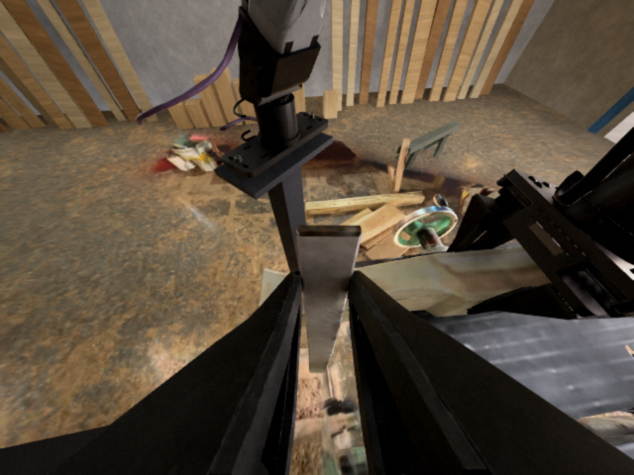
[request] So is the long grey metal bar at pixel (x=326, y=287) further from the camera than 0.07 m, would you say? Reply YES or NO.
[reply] YES.
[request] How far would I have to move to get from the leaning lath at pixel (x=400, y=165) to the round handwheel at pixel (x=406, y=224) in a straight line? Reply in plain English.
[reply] 1.134 m
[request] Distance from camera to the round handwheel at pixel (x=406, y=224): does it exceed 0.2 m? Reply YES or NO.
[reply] YES.
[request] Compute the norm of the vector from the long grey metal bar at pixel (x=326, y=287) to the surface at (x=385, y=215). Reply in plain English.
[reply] Around 1.428 m, point to point.
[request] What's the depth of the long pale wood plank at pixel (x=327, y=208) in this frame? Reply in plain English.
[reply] Depth: 1.474 m.
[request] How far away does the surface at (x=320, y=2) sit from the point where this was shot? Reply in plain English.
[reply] The camera is 0.185 m from the surface at (x=320, y=2).
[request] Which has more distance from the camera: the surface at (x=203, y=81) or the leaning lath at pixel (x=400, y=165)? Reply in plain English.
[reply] The leaning lath at pixel (x=400, y=165) sits farther back.
